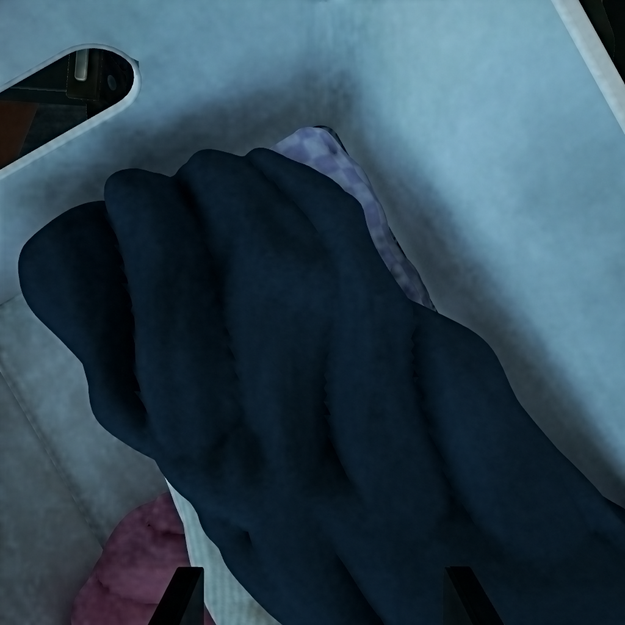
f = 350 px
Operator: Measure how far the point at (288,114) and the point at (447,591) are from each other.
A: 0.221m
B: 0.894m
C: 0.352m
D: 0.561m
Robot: A
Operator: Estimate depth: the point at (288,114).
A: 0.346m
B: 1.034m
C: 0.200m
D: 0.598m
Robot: C
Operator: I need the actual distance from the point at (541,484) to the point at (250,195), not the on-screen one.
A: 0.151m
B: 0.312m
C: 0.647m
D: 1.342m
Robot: A
